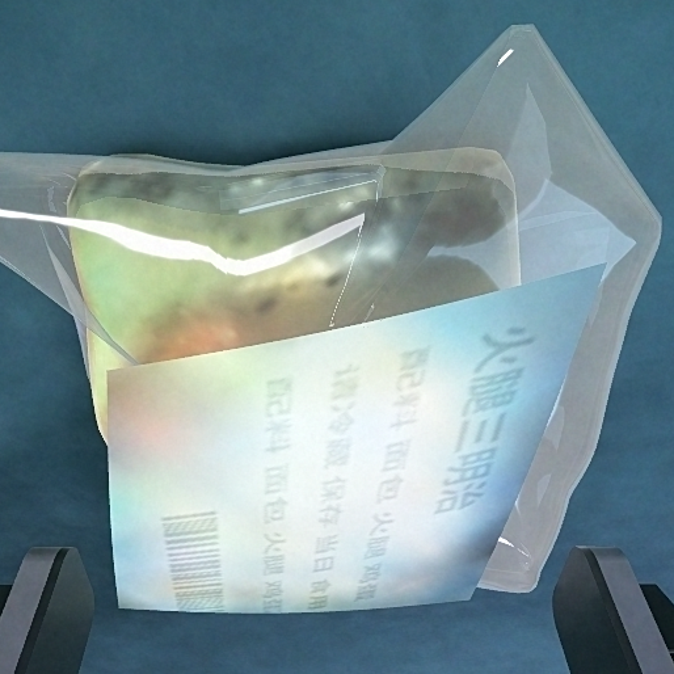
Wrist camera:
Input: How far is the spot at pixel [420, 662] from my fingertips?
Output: ~0.181 metres.
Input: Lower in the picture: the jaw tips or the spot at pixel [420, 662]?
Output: The spot at pixel [420, 662].
